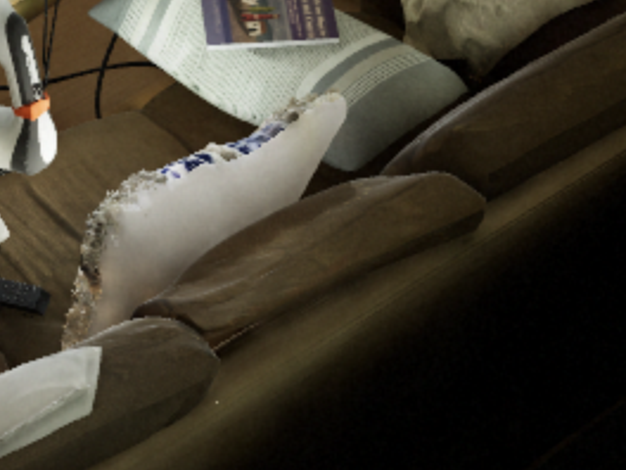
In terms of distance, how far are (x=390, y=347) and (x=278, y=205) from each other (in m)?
0.32

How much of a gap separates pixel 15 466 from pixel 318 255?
1.964 ft

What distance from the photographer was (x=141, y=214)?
3822mm

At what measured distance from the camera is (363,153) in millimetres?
4388

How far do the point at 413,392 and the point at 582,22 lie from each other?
837mm

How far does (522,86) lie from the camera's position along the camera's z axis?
4.05 m

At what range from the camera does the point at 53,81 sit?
17.936ft

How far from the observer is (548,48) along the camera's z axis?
4.55 meters

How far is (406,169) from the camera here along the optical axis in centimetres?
409.4

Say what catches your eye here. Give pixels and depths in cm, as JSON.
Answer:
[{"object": "book", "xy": [276, 27], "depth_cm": 452.1}, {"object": "striped pillow", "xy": [250, 86], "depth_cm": 451.1}, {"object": "white cloth", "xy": [24, 395], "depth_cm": 348.7}]

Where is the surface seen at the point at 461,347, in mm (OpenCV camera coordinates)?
(229, 174, 4044)

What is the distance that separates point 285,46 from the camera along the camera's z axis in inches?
177.36

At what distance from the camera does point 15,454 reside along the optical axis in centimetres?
344.3

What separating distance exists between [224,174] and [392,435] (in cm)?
48.8

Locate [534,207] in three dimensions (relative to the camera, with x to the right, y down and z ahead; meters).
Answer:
(0.340, -0.042, 3.999)
